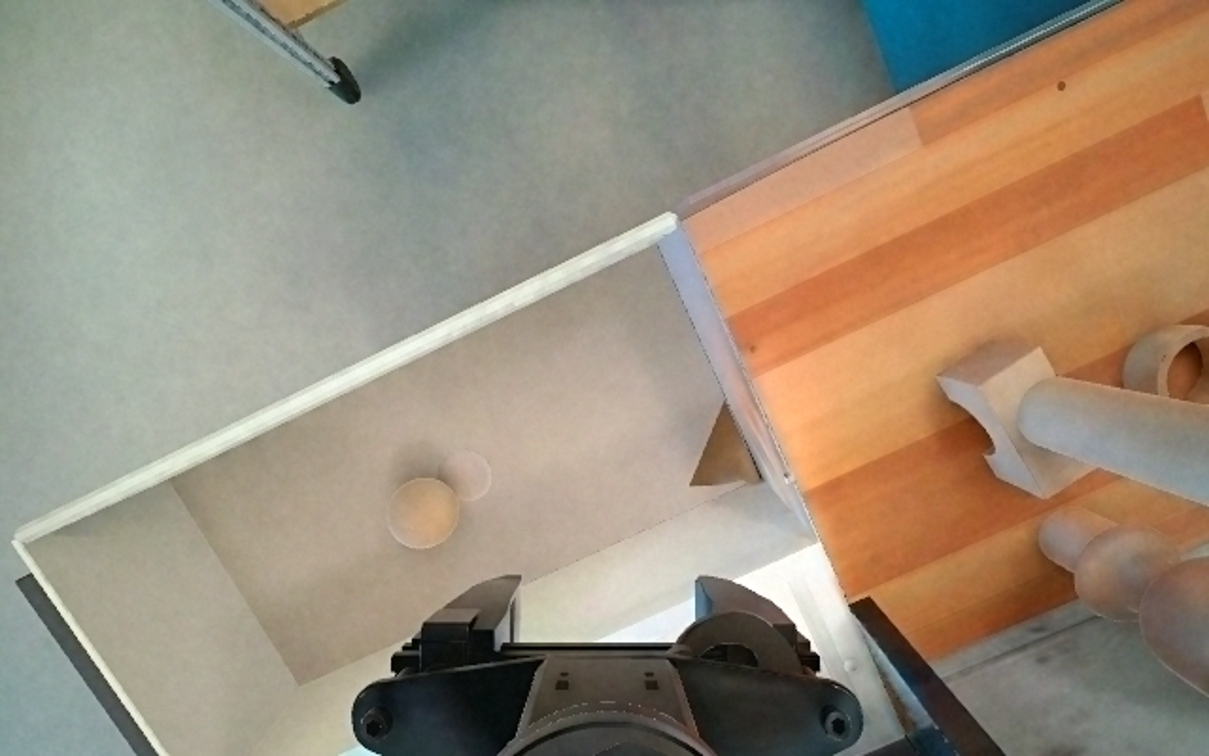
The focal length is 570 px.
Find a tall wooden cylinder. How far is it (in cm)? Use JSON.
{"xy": [1155, 450], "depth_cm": 17.3}
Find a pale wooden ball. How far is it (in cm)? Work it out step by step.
Position in the image: (424, 509)
Edges: (387, 513), (459, 513)
Apparent size = 459 - 387 = 72 px
Physical size ~ 3.9 cm
Distance = focal length * physical size / apparent size = 570 * 3.9 / 72 = 30.9 cm
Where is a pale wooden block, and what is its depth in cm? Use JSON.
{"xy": [1002, 375], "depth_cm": 22.8}
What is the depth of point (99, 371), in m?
0.79
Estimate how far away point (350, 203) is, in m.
0.76
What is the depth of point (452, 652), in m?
0.13
